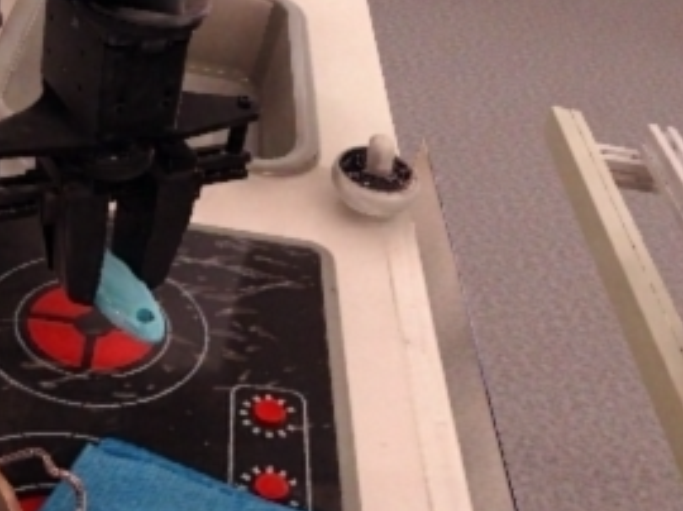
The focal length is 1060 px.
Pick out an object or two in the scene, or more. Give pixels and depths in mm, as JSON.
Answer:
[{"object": "utensil", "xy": [140, 307], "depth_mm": 354}]

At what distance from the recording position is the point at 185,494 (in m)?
0.356

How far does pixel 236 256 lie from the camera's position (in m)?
0.480

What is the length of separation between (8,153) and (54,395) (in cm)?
11.2

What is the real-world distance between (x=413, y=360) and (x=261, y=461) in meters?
0.099

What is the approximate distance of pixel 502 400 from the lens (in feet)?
4.750

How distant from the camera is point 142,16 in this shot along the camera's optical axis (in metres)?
0.297

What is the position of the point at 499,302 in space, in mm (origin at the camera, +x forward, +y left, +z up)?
(1631, -239, -71)

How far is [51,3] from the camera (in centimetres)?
32.9

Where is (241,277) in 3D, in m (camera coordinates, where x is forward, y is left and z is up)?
(0.469, 0.045, -0.010)

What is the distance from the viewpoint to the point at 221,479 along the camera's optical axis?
1.225 feet

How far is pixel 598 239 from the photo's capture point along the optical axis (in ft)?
1.930

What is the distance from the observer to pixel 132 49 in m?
0.309
